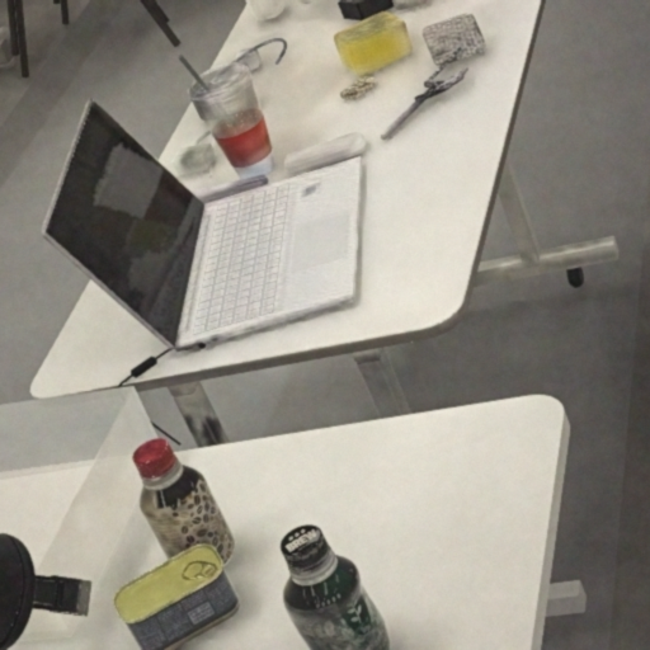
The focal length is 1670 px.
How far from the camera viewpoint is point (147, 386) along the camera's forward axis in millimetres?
2092

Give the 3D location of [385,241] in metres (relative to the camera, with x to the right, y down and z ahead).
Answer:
(0.078, -0.107, 2.154)

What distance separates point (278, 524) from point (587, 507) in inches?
46.47

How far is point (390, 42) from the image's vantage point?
258.5 centimetres

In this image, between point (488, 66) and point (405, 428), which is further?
point (488, 66)

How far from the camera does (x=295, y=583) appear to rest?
1317mm

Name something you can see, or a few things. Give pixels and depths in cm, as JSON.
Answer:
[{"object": "red-capped bottle", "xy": [165, 503], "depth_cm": 148.9}, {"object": "laptop", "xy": [196, 254], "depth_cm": 228.3}, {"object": "drink cup", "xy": [243, 139], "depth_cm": 239.7}, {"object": "black-capped bottle", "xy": [338, 599], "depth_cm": 130.7}, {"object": "rectangular can", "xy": [194, 588], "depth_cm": 144.5}]

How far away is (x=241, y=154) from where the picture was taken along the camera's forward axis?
2412 millimetres

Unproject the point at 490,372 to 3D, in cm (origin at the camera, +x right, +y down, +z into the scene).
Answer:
(30.2, 8.7, 304.1)

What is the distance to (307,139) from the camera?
2491mm

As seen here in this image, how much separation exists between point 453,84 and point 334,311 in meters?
0.531

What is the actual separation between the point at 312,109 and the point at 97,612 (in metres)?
1.198

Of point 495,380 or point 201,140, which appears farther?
point 495,380

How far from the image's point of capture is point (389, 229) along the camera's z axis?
2178 mm

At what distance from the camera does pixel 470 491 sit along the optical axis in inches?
59.18

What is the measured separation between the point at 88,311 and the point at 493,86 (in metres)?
0.666

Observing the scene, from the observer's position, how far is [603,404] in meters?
2.846

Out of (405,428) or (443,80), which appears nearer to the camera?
(405,428)
